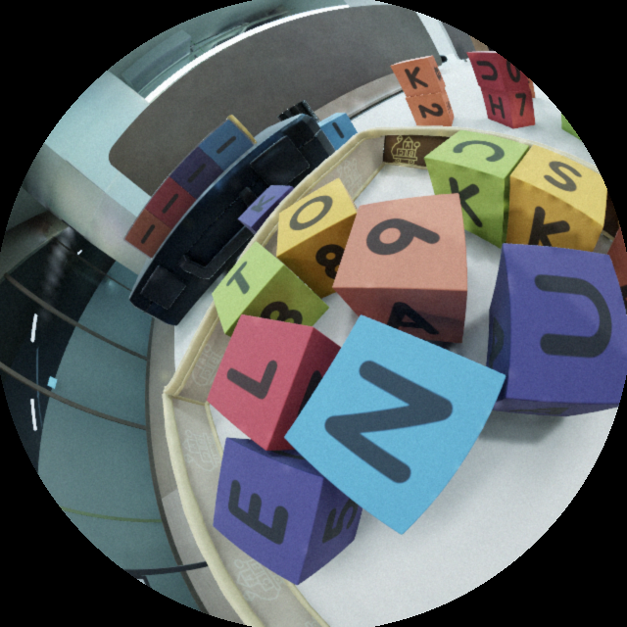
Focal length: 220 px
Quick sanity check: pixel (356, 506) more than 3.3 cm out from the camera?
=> yes
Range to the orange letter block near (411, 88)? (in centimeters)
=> 14.7 cm
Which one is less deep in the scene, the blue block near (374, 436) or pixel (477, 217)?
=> the blue block near (374, 436)
